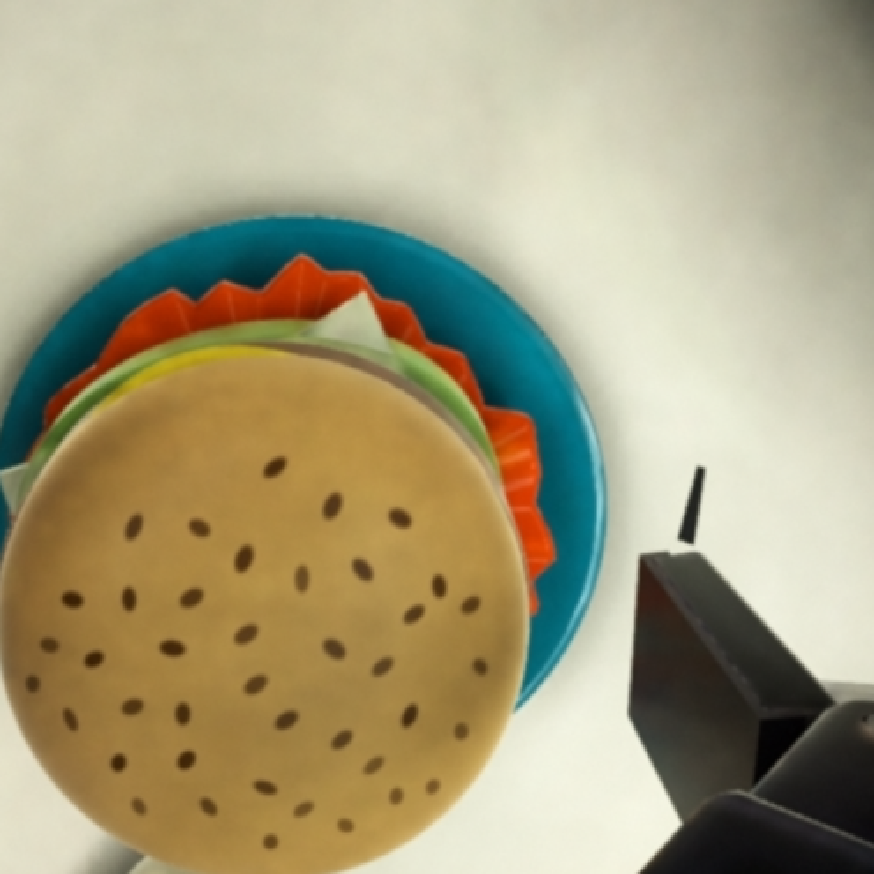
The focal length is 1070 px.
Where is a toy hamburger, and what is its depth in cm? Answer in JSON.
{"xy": [351, 615], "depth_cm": 11.3}
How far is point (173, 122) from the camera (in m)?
0.165
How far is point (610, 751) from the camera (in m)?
0.195
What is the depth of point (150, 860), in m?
0.196
